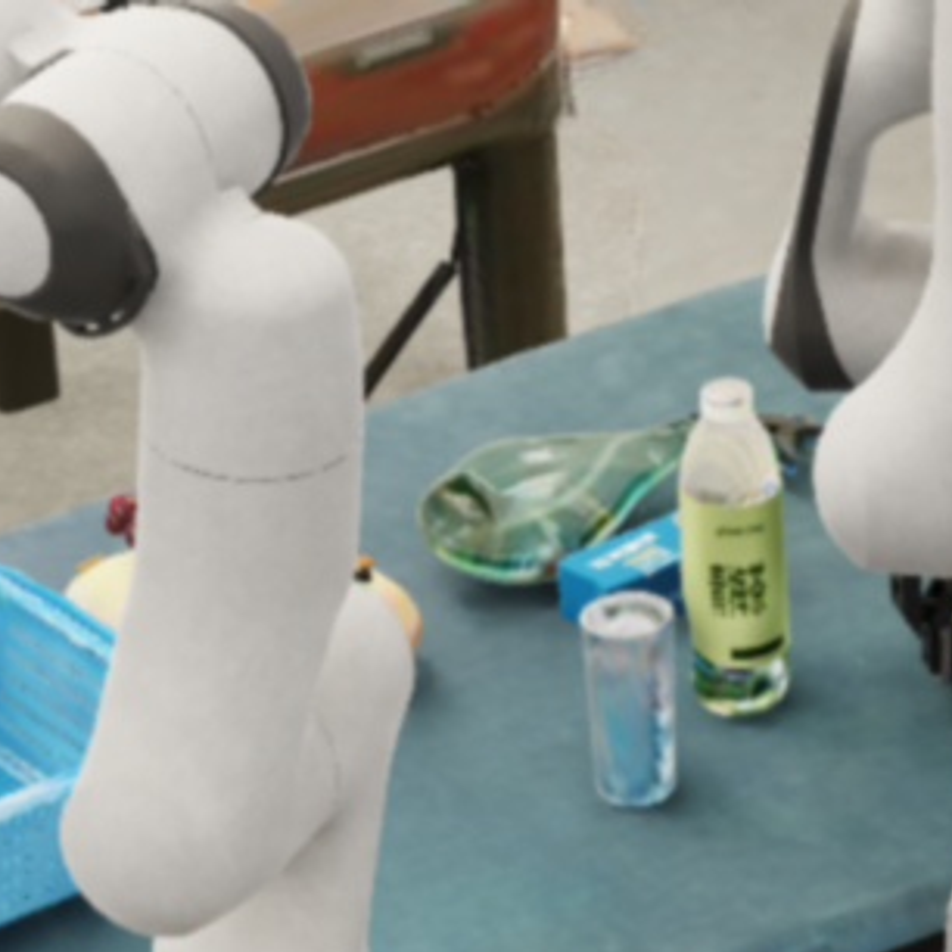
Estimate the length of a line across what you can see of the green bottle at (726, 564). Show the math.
Actual span ~ 6.1 cm
Edge pixels: (681, 566), (786, 562)
Span in the image = sqrt((786 - 681)**2 + (566 - 562)**2) = 105 px
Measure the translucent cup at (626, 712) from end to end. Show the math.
Actual span ~ 12.6 cm
Edge pixels: (626, 591), (626, 805)
Span in the image = 805 - 591 = 214 px
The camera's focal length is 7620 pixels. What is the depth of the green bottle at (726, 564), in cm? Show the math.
Distance = focal length * actual span / span in the image = 7620 * 6.1 / 105 = 442.7 cm
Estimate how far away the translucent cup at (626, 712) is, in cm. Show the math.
Distance = focal length * actual span / span in the image = 7620 * 12.6 / 214 = 448.7 cm
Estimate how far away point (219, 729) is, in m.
3.750
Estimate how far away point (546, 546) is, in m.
4.643
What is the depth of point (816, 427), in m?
4.752
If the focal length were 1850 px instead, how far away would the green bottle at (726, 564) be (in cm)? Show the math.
Distance = focal length * actual span / span in the image = 1850 * 6.1 / 105 = 107.5 cm
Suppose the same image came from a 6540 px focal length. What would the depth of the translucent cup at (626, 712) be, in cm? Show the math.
Distance = focal length * actual span / span in the image = 6540 * 12.6 / 214 = 385.1 cm
